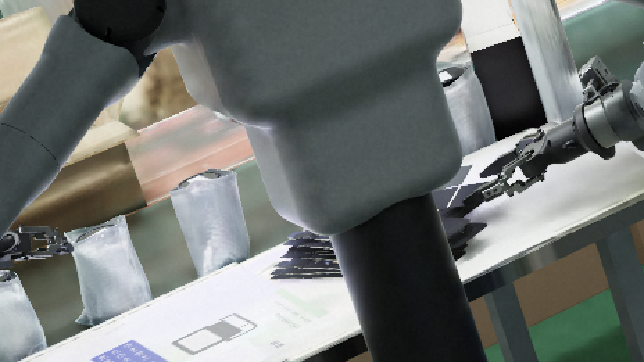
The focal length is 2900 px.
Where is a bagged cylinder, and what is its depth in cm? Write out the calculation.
Position in the image: (197, 208)
Opposite edges: (183, 230), (242, 209)
Apparent size = sqrt((242 - 183)**2 + (230 - 209)**2) = 63 px
Real size ~ 8.6 cm
Depth = focal length * real size / apparent size = 2900 * 8.6 / 63 = 395.9 cm
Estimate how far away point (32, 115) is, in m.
3.097
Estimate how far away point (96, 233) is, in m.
3.858
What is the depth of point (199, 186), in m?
3.905
